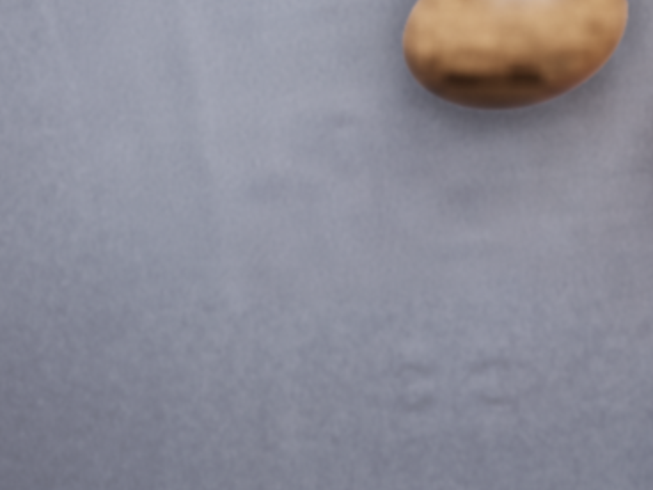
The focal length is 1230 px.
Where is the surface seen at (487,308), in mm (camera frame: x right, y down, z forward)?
(46, 18, 360)

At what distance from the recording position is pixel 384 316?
36.3 cm

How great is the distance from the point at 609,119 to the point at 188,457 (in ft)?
0.519

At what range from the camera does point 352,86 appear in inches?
14.12

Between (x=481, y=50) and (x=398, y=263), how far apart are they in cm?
7.5

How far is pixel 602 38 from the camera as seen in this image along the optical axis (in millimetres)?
317

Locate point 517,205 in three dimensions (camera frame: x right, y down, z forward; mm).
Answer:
(55, -12, 357)

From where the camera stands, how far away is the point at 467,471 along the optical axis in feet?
1.192

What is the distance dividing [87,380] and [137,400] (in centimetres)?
1.6

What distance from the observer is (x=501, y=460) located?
0.362m

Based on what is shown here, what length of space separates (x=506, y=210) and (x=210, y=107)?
9.2 centimetres

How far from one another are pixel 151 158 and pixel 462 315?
4.03 inches

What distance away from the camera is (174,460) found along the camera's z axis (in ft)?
1.217

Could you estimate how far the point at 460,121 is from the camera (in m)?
0.357

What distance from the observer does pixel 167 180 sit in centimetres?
36.5

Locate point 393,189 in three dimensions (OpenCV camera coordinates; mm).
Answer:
(19, -16, 360)

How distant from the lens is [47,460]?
0.374m

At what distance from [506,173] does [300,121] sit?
0.202ft
